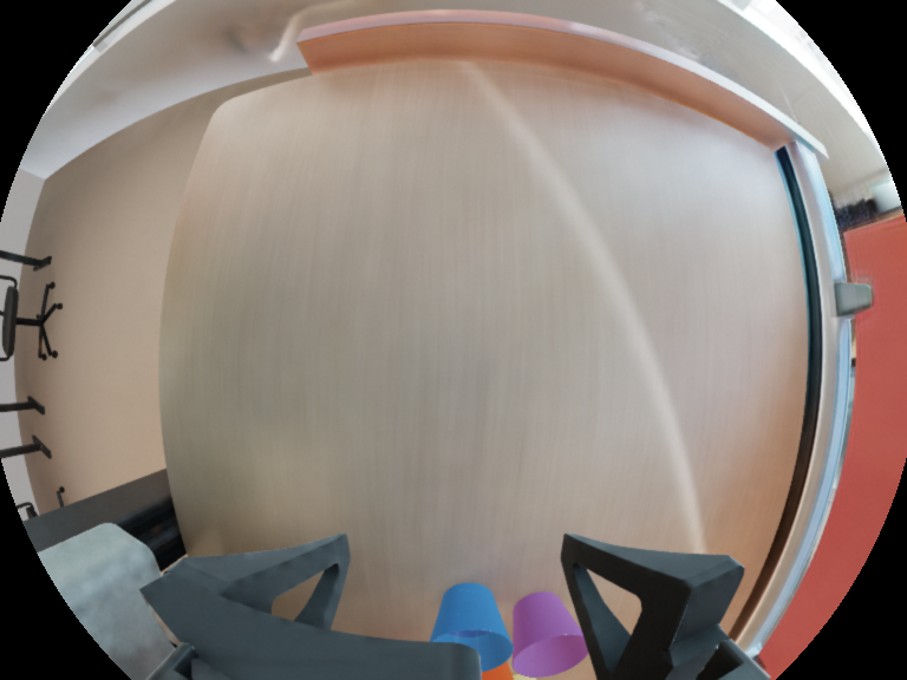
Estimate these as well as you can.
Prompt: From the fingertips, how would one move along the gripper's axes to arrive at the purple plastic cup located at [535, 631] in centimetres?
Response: right by 7.6, down by 18.4, forward by 10.0

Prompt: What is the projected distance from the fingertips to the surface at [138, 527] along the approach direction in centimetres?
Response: 10.3

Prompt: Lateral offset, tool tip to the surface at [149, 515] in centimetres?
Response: left by 39.9

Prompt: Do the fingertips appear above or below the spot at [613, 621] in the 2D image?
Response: above

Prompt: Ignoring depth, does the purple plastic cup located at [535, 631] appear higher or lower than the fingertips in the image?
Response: lower

